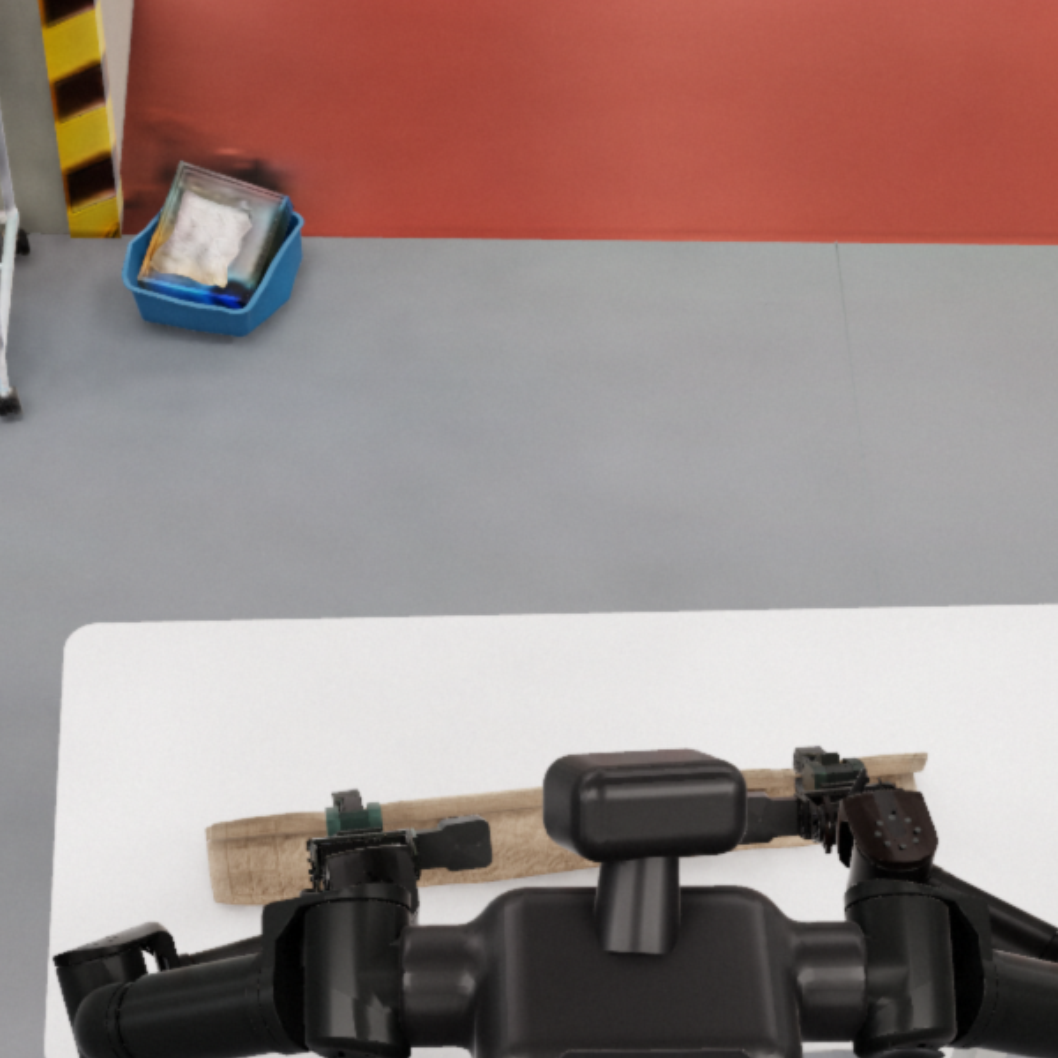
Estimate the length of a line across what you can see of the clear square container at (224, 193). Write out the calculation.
True size ≈ 19.6 cm
Opposite edges: (156, 223), (271, 261)
Size in the image = √((271 − 156)² + (261 − 223)²) = 121 px
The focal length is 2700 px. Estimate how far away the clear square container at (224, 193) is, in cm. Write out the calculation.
Distance = focal length × true size / size in the image = 2700 × 19.6 / 121 = 437.4 cm
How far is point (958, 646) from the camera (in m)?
3.138
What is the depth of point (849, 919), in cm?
224.2
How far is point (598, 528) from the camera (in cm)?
427.7
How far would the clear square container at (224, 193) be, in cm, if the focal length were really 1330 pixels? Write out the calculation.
Distance = focal length × true size / size in the image = 1330 × 19.6 / 121 = 215.4 cm
